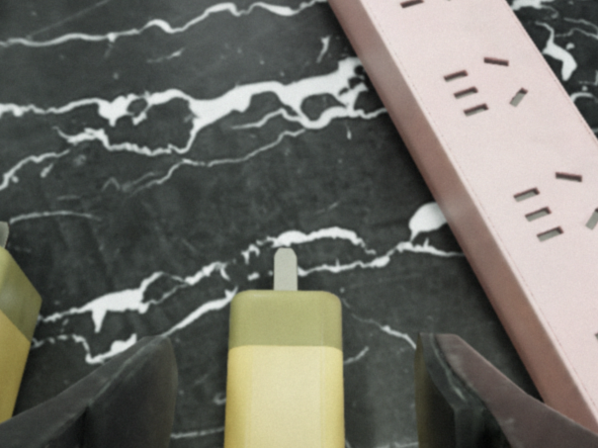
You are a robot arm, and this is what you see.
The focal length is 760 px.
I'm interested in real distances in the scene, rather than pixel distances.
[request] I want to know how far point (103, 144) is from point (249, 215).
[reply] 5.2 cm or so.
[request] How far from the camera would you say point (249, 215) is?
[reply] Point (249, 215) sits about 23.1 cm away.
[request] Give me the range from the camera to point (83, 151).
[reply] The depth is 23.8 cm.
